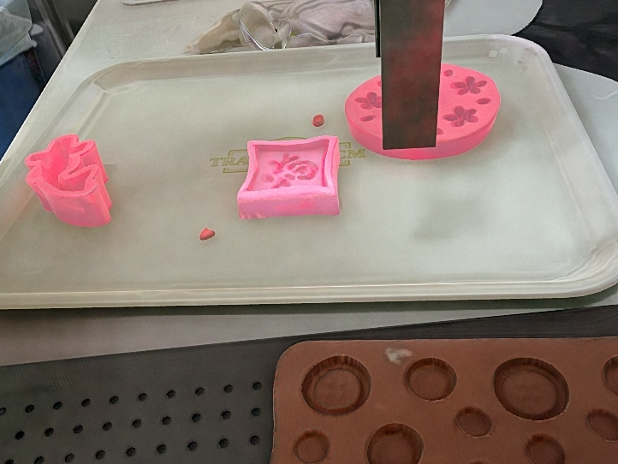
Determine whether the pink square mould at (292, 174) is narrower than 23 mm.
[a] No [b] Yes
[a] No
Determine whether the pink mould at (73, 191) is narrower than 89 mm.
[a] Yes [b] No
[a] Yes
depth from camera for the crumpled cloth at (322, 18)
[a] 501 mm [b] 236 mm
[a] 501 mm
